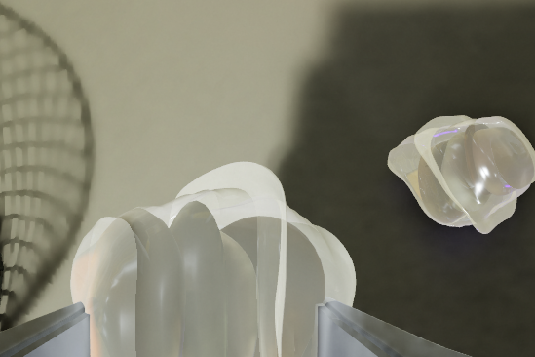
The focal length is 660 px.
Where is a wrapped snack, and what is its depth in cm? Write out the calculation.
Location: (445, 174)
Edges: (421, 207), (518, 128)
Size in the image = sqrt((518 - 421)**2 + (207 - 128)**2) = 125 px
Actual size ~ 4.0 cm
Distance from the camera = focal length * actual size / size in the image = 660 * 4.0 / 125 = 21.1 cm
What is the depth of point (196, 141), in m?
0.255
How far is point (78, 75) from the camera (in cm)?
27.3
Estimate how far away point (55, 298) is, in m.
0.243
